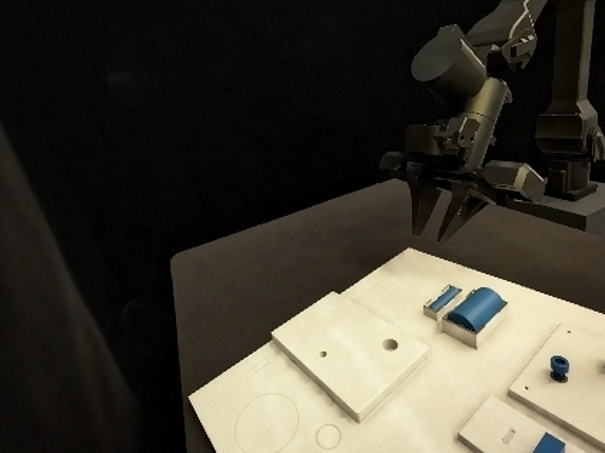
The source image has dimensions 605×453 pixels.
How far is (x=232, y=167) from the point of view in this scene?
134.4 centimetres

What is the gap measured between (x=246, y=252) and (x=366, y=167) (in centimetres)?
103.0

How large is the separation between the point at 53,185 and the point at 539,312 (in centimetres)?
128.6

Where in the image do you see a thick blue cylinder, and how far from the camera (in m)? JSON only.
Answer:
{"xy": [478, 306], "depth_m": 0.394}

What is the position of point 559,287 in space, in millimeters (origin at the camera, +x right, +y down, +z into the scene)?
(313, 71, 450)

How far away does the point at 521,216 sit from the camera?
2.021 feet

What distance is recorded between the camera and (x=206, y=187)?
4.369ft

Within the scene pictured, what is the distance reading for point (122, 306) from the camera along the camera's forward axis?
1.347 m

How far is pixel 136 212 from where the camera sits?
1.263 meters

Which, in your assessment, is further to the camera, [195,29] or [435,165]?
[195,29]

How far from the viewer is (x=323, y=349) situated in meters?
0.405

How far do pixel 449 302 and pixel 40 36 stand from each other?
1298 millimetres

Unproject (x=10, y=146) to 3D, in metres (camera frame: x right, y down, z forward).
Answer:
(-0.830, -0.230, 0.936)

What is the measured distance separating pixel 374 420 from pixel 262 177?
115.8cm

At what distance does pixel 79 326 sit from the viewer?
42.05 inches

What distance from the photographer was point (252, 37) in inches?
47.67

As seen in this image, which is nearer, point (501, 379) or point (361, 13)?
point (501, 379)

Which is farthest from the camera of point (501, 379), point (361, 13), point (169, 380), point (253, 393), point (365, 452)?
point (169, 380)
